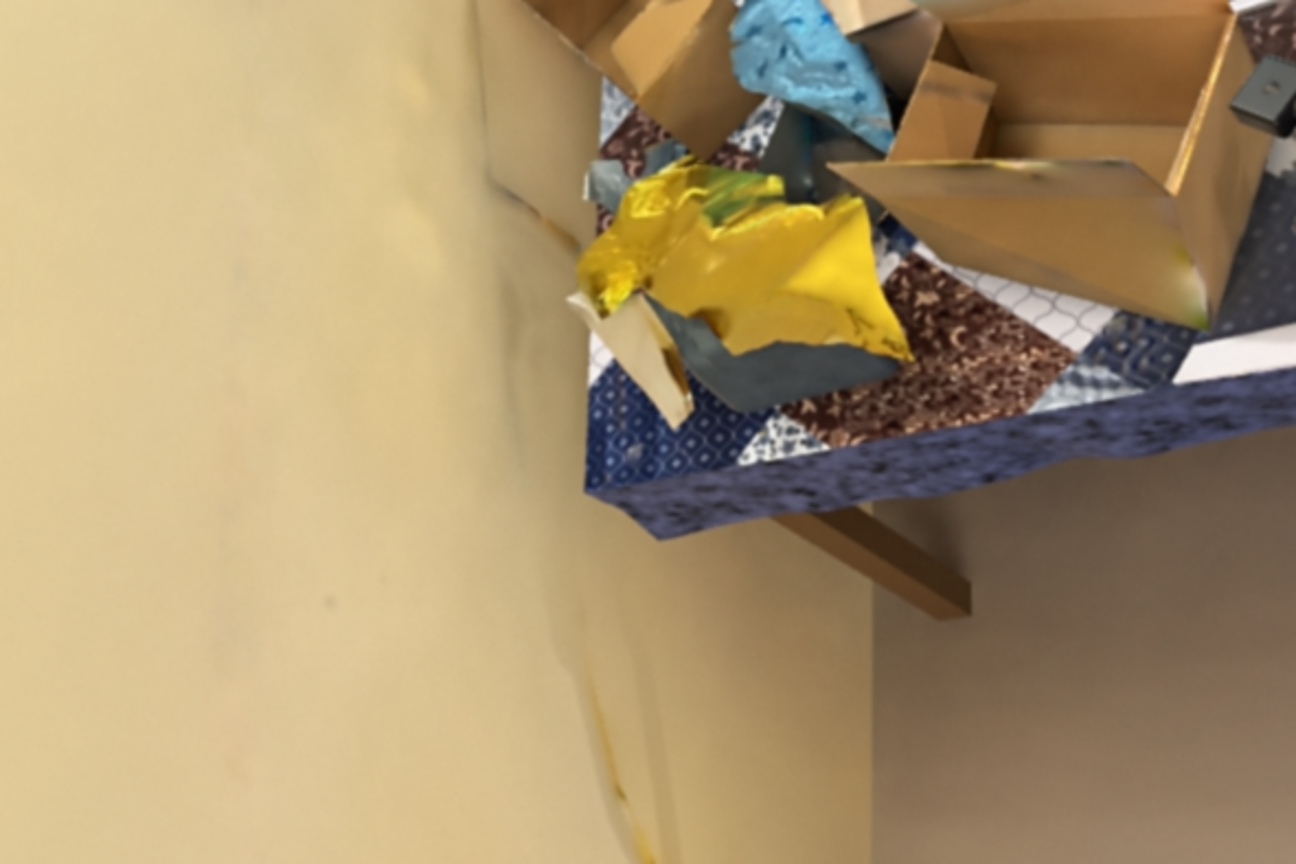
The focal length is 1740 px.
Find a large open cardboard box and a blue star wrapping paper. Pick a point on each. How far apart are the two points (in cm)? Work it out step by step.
Large open cardboard box: pixel (1101, 112), depth ≈ 162.8 cm
Blue star wrapping paper: pixel (790, 55), depth ≈ 175.3 cm
Offset across the image ≈ 29.0 cm
Depth offset = 175.3 − 162.8 = 12.5 cm
Total distance = √(offset across the image² + depth offset²) = √(29.0² + 12.5²) = 31.6 cm
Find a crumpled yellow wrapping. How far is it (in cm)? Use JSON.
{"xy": [683, 216], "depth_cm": 178.8}
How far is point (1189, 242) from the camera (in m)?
1.46
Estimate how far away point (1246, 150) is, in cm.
150.3
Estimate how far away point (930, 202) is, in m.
1.57
